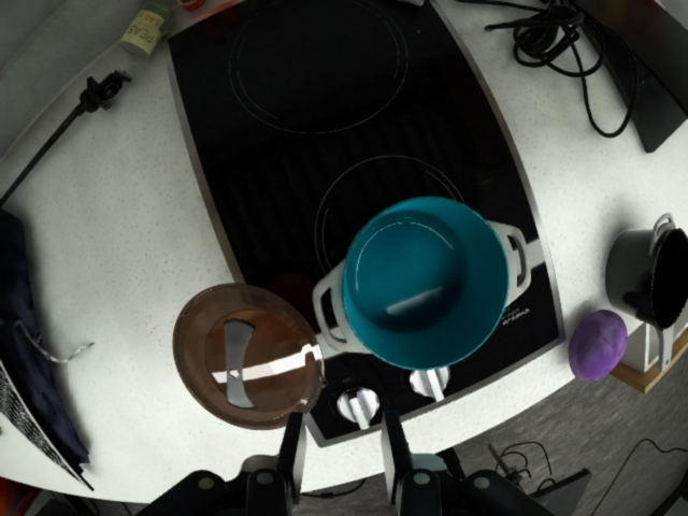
Operator: Tell me whether the black cable near x=601, y=55 is above or below the gripper axis in the wrist view, and how far. A rough figure will do. Say it as you would aloud.
Robot: Up: twenty-seven centimetres
Operator: How much should the hand move up or down, in its own frame, to line up with the black pot near x=647, y=264? A rough figure will do. Say it as you would aloud.
Robot: Up: six centimetres
Operator: Along the hand's own axes, what displacement gets it to the dark blue cloth near x=42, y=388? A rough figure will do. Say it as you would aloud.
Robot: Left: thirty-nine centimetres; down: eleven centimetres; forward: ten centimetres
Operator: Is the purple eggplant plush near x=604, y=337 on the gripper's right or left side?
Robot: Right
Operator: Fingertips: closer than 20 centimetres to the teal pot near x=418, y=316?
Robot: Yes
Operator: 20 centimetres forward along the gripper axis — would that still leave it short of the black cable near x=601, y=55?
Robot: No
Operator: How far are you from the spot at pixel x=149, y=160? Measure from the fingertips. A rough figure will do. Say it as you would aloud.
Robot: Thirty centimetres
